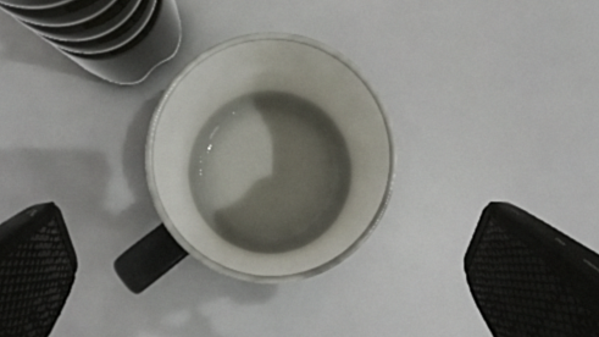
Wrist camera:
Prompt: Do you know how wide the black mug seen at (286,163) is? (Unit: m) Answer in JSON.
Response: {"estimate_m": 0.083}

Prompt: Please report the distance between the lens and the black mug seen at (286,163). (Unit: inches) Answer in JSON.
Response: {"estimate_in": 8.2}

